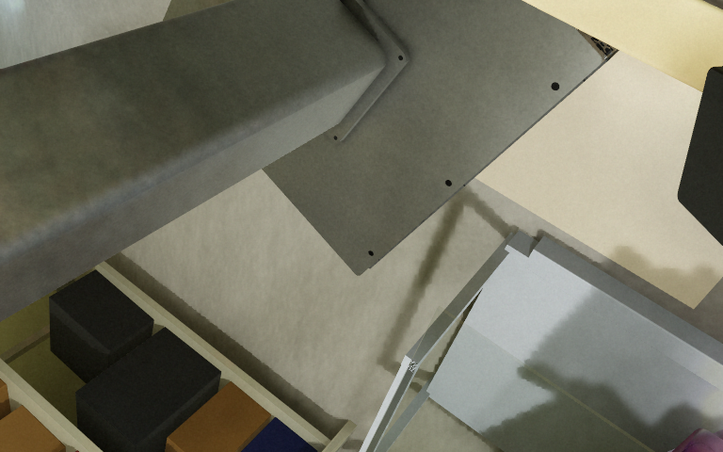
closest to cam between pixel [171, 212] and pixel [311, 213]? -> pixel [171, 212]
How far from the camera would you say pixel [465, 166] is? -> about 86.6 cm
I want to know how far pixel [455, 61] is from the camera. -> about 80.6 cm
